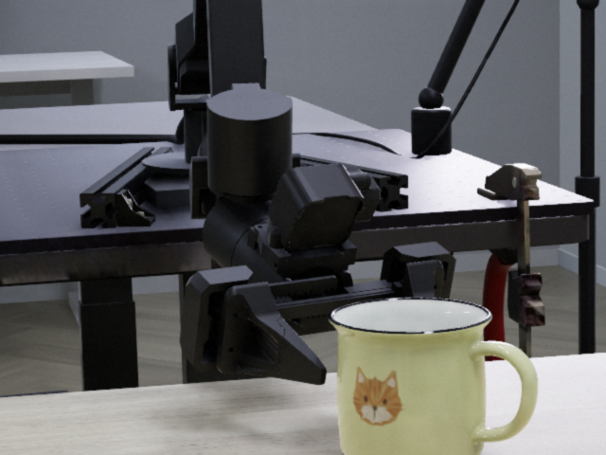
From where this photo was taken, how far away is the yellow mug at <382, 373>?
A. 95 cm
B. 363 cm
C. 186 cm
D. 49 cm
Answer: A.
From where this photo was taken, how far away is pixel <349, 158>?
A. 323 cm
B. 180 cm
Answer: B.
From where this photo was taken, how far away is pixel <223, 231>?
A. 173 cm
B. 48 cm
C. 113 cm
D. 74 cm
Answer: C.
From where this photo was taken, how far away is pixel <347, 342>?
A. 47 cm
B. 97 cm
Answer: B.
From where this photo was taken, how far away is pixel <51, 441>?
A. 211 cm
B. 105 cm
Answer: B.
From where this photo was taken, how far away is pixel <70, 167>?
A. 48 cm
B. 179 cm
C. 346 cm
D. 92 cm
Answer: B.
